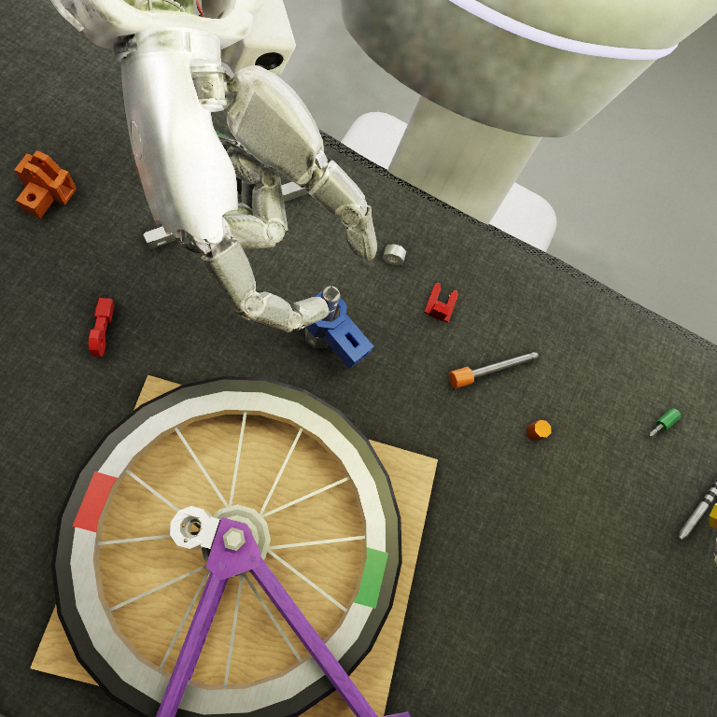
Operator: The clip near x=438, y=310 vs point x=404, y=605: is the first one nearer the camera?
Robot: No
Operator: How far is the bicycle wheel near x=184, y=566 from me, looking through this camera? [cm] Just the number.
Robot: 51.2
Operator: Which has more distance from the camera: point x=130, y=217 or point x=2, y=568?
Robot: point x=130, y=217
Operator: From the camera's point of view, is the lever near x=102, y=308 or point x=430, y=171 farther away?
Robot: point x=430, y=171
Operator: Please estimate how far point x=430, y=171 lies from the clip near x=438, y=310. [cm] Just the number.
Robot: 22.5
Operator: How far away from the viewer does point x=625, y=152 sit? [cm] Just the number.
Robot: 173.0
